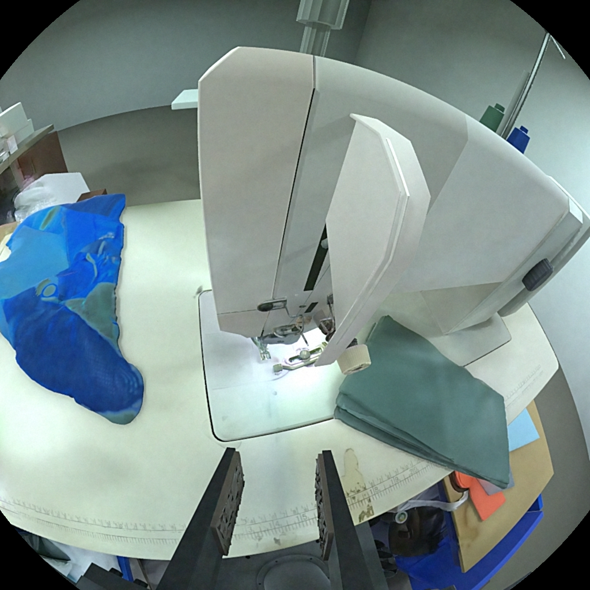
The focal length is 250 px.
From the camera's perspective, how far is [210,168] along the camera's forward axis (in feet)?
0.216

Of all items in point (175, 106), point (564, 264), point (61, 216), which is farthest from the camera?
point (175, 106)

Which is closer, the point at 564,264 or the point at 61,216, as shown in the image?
the point at 564,264

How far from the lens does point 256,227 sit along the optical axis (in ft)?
0.295

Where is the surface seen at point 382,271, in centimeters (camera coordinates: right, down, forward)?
(2.2, -0.6, 6.1)

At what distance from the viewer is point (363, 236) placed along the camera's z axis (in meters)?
0.068

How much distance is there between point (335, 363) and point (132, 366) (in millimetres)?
224

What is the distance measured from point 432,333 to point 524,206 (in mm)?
241

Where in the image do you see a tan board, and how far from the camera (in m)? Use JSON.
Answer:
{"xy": [525, 462], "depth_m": 0.392}

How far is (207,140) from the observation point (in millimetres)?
58

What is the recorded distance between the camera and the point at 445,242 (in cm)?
12.8

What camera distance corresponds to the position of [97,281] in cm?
25.7

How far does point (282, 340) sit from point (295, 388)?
81mm

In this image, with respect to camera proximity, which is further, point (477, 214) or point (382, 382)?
point (382, 382)

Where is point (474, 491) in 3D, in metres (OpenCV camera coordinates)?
(0.419, 0.459, 0.350)

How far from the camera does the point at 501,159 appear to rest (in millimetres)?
81

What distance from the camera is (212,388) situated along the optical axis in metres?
0.232

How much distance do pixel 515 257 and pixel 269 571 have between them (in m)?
0.794
